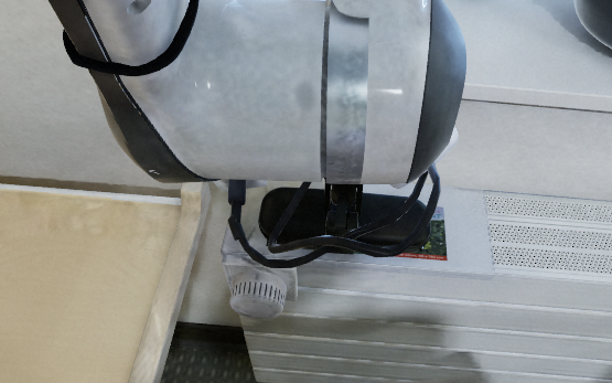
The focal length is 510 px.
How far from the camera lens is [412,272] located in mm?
557

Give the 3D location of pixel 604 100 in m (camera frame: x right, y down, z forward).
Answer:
(0.292, -0.088, 0.481)

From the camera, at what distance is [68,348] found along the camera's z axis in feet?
1.349

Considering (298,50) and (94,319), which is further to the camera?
(94,319)

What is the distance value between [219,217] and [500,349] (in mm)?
441

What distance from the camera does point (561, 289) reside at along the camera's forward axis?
21.89 inches

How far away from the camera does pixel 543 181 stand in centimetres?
59.8

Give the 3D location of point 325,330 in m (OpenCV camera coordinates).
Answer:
(0.028, 0.194, 0.702)

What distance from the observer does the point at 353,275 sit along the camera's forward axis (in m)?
0.577

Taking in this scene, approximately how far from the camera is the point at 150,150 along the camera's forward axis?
25.1cm

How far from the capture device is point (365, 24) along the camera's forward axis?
0.781 ft

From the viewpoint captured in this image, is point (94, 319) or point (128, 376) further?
point (94, 319)

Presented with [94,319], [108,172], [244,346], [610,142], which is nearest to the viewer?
[94,319]

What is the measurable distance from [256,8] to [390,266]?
36.8cm

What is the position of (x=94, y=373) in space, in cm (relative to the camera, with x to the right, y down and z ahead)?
(-16.2, 14.0, 39.8)

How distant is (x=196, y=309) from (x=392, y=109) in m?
0.833

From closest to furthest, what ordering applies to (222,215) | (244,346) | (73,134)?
1. (73,134)
2. (222,215)
3. (244,346)

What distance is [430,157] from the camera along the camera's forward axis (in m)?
0.254

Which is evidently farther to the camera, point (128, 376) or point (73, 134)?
point (73, 134)

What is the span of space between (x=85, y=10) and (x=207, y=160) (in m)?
0.100

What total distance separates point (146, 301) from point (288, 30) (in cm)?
28.8

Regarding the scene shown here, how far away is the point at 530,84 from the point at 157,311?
0.402m

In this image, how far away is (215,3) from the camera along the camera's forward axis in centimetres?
24.9
